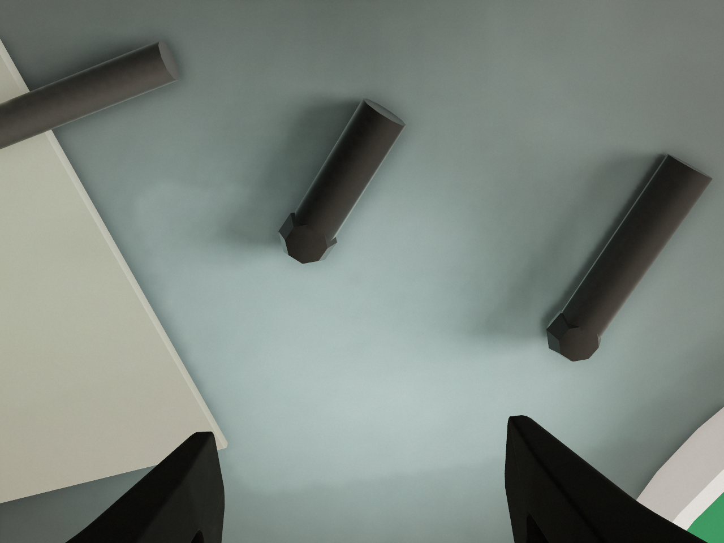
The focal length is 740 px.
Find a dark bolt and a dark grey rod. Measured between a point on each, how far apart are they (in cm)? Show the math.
Dark bolt: pixel (350, 151), depth ≈ 22.9 cm
Dark grey rod: pixel (61, 106), depth ≈ 22.5 cm
Offset in the image plane ≈ 8.9 cm
Depth offset = 22.9 − 22.5 = 0.4 cm
Distance = √(offset in the image plane² + depth offset²) = √(8.9² + 0.4²) = 8.9 cm
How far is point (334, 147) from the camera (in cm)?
23.5
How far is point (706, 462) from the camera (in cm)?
27.4
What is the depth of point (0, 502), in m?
0.310
